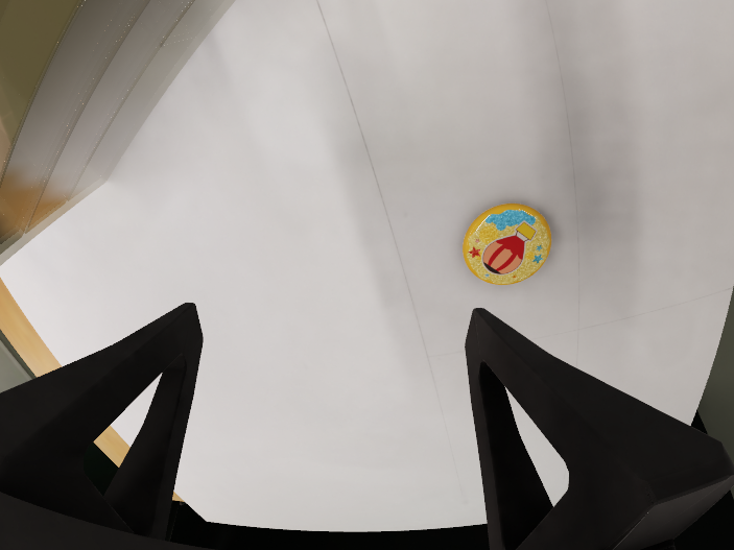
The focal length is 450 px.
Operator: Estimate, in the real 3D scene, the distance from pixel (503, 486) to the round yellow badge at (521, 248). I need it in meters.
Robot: About 0.129 m.
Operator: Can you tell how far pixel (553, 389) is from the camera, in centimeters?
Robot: About 7.1 cm.
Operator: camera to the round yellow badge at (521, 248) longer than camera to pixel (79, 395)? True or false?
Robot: True.
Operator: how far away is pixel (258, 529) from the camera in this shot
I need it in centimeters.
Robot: About 122.0 cm.
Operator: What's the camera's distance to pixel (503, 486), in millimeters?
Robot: About 93 mm.
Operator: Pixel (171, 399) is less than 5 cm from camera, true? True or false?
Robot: False.
